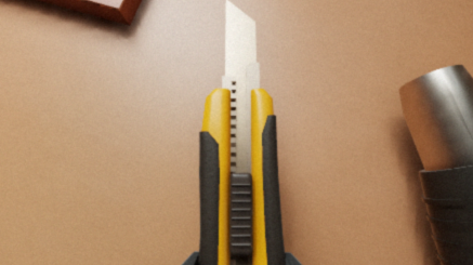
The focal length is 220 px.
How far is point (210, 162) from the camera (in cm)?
9.9
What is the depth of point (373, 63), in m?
0.18
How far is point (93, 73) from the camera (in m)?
0.18
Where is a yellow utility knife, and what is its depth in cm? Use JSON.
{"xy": [242, 208], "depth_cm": 9.3}
